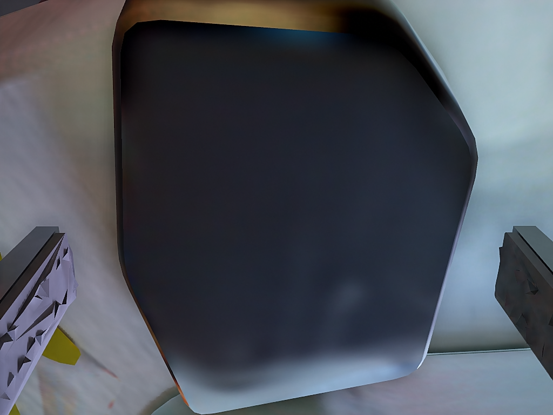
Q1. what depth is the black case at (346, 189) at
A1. approximately 10.5 cm

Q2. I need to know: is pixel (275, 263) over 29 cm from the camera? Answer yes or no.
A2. no

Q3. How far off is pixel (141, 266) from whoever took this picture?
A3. approximately 11.7 cm

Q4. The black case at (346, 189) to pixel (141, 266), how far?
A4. approximately 4.4 cm

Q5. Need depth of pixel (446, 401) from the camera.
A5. approximately 16.9 cm

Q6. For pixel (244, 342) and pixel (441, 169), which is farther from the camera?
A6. pixel (244, 342)

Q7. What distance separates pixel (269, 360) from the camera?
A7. approximately 14.0 cm

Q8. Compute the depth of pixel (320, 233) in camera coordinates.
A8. approximately 11.2 cm

